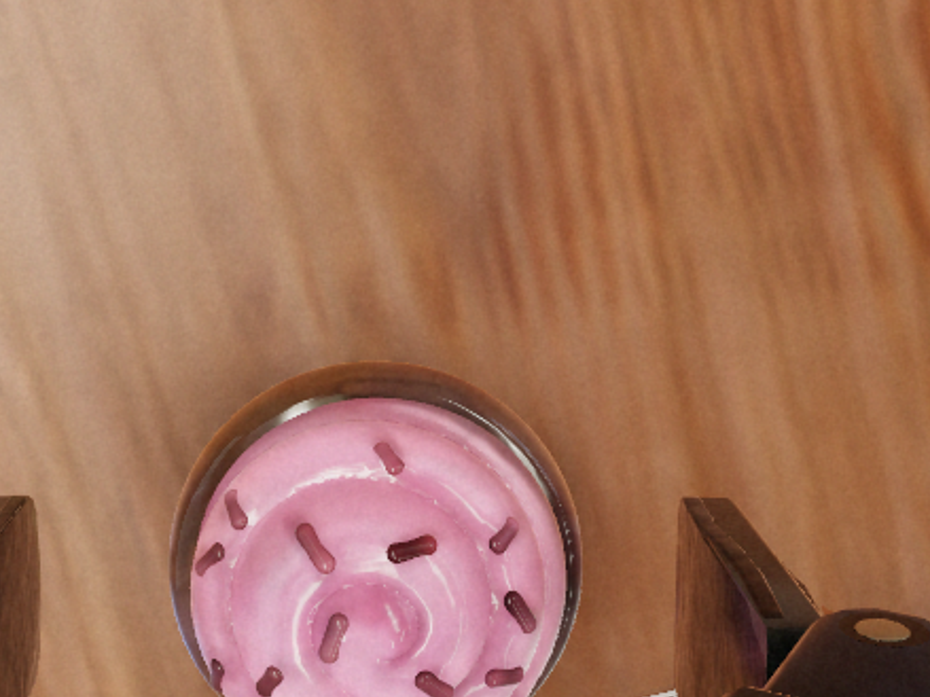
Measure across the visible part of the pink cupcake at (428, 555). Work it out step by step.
Actual size ≈ 4.9 cm
Edges: (169, 555), (582, 555)
Size in pixels = 582 - 169 = 413 px
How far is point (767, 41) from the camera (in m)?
0.173
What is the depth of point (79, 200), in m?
0.176
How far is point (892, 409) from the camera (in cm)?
18.3
